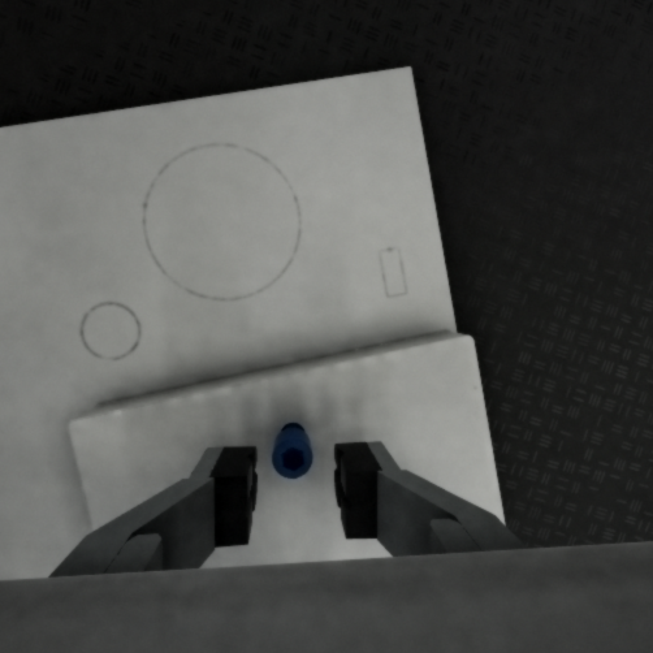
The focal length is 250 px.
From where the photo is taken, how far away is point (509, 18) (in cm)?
11.7

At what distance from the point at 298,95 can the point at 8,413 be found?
170 millimetres

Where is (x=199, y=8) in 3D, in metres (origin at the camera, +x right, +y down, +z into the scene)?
(-0.055, -0.133, 0.095)

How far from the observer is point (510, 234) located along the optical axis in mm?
125

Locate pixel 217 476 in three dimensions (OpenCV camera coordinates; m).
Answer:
(-0.028, 0.037, 0.062)

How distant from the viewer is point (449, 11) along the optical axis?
11.3 cm

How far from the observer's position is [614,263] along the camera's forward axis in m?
0.135

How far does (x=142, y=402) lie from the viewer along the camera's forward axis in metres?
0.086

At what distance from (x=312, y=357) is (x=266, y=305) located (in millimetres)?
29

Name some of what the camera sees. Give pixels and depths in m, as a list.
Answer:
- small blue fastener (295, 445): 0.079 m

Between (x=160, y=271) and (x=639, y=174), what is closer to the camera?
(x=160, y=271)

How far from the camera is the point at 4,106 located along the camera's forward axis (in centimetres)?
8.5

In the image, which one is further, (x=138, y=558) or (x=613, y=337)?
(x=613, y=337)

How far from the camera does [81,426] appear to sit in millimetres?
81

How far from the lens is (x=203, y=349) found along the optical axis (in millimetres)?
99

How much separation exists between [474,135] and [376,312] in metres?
0.093

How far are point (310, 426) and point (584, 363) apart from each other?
13.6 centimetres

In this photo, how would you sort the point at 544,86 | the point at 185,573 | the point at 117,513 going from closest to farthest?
1. the point at 185,573
2. the point at 117,513
3. the point at 544,86
